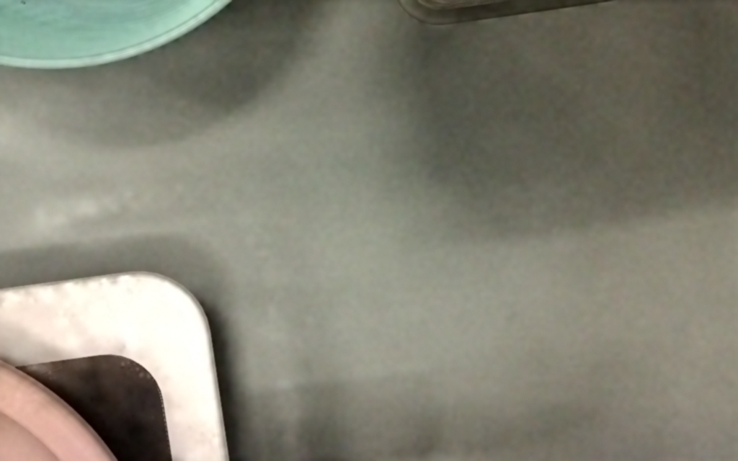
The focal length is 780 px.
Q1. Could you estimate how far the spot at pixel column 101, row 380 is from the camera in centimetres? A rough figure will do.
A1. Roughly 20 centimeters

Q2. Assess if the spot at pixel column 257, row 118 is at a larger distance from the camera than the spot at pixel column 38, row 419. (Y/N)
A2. Y

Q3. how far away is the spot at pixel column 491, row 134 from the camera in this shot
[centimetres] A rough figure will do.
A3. Roughly 24 centimeters

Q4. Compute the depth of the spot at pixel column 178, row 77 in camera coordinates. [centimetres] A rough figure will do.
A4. Roughly 23 centimeters

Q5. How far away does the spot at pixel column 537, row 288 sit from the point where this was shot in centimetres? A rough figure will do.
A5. Roughly 24 centimeters

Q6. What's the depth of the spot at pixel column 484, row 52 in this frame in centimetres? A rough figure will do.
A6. Roughly 24 centimeters

